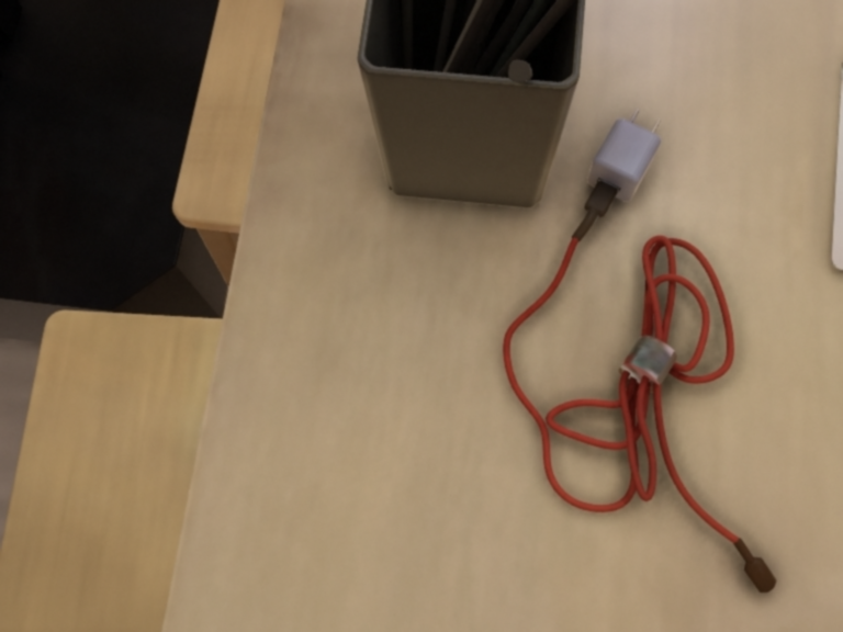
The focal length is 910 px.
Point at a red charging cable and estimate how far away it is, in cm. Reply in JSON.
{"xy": [648, 350], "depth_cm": 43.6}
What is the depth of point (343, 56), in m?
0.519
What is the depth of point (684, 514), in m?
0.439
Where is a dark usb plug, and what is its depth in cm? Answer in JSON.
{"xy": [608, 191], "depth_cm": 47.4}
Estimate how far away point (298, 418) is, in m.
0.458
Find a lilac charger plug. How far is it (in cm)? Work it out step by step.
Position in the image: (611, 165)
Edge pixels: (603, 141), (650, 164)
Size in pixels = sqrt((650 - 603)**2 + (164 - 141)**2) = 52 px
Real size ~ 2.6 cm
Distance = focal length * real size / size in pixels = 910 * 2.6 / 52 = 45.5 cm
